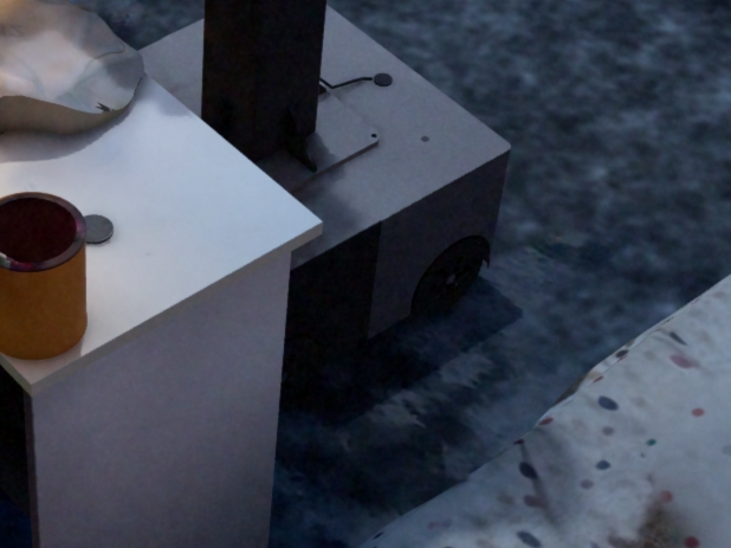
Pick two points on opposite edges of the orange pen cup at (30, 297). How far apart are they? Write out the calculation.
Physical size ≈ 16.3 cm
Edges: (29, 191), (31, 359)
Size in the image = √((31 - 29)² + (359 - 191)²) = 168 px
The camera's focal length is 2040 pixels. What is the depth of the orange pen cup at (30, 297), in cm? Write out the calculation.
Distance from the camera = focal length × physical size / size in the image = 2040 × 16.3 / 168 = 197.9 cm
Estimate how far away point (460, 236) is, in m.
2.971
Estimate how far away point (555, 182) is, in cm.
329.6
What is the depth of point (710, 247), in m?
3.202
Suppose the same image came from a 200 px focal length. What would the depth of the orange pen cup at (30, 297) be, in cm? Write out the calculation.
Distance from the camera = focal length × physical size / size in the image = 200 × 16.3 / 168 = 19.4 cm
